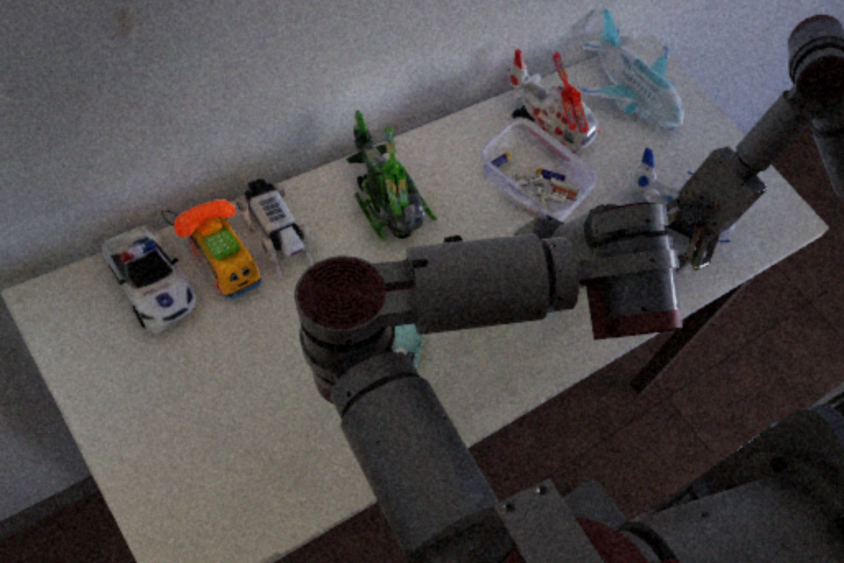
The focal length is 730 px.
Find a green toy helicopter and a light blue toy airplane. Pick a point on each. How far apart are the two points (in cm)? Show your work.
Green toy helicopter: pixel (385, 193), depth ~ 106.2 cm
Light blue toy airplane: pixel (642, 91), depth ~ 127.5 cm
Offset in the image plane ~ 48.0 cm
Depth offset = 127.5 - 106.2 = 21.3 cm
Straight-line distance = sqrt(offset in the image plane**2 + depth offset**2) = sqrt(48.0**2 + 21.3**2) = 52.5 cm
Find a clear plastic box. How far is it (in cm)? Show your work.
Location: (530, 145)
Edge pixels: (490, 137), (578, 205)
Size in pixels = sqrt((578 - 490)**2 + (205 - 137)**2) = 111 px
True size ~ 18.2 cm
Distance from the camera = focal length * true size / size in pixels = 730 * 18.2 / 111 = 119.7 cm
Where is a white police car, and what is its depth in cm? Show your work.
Location: (170, 297)
Edge pixels: (127, 232), (175, 322)
Size in pixels = sqrt((175 - 127)**2 + (322 - 232)**2) = 102 px
True size ~ 14.6 cm
Distance from the camera = focal length * true size / size in pixels = 730 * 14.6 / 102 = 104.5 cm
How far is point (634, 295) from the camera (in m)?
0.60
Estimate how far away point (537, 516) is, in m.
0.41
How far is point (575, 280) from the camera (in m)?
0.59
